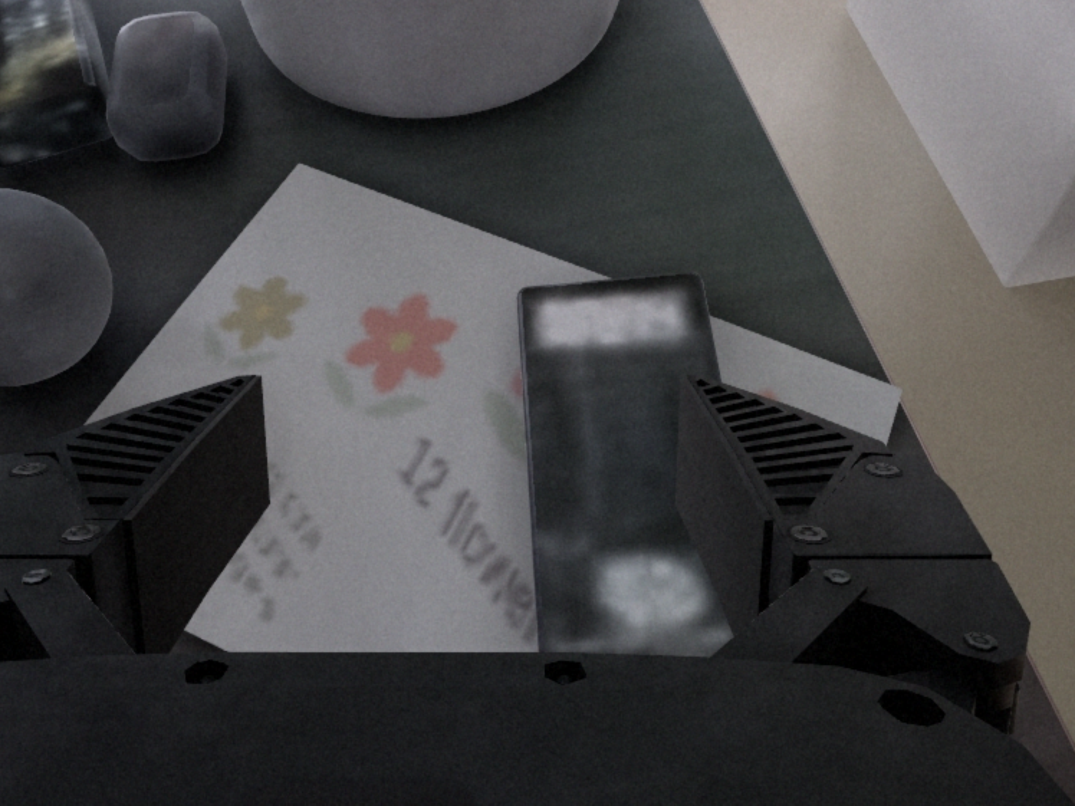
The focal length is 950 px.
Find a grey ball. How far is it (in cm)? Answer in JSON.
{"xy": [12, 282], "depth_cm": 25.0}
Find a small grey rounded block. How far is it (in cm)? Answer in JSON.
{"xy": [183, 56], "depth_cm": 33.3}
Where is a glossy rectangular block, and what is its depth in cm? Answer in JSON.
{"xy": [40, 96], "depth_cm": 32.6}
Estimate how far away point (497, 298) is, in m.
0.294
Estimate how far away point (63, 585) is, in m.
0.105
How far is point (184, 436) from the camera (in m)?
0.153
